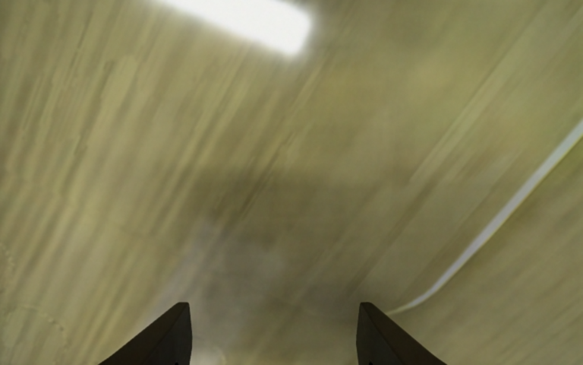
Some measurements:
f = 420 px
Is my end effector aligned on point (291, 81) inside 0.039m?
no
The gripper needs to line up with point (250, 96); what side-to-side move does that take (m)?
left: 0.006m
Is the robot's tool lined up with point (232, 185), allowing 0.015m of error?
no
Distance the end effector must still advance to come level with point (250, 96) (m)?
0.024m
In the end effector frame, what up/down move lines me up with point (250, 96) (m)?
up: 0.054m
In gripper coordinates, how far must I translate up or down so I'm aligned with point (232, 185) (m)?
up: 0.029m
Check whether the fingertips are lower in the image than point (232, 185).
yes
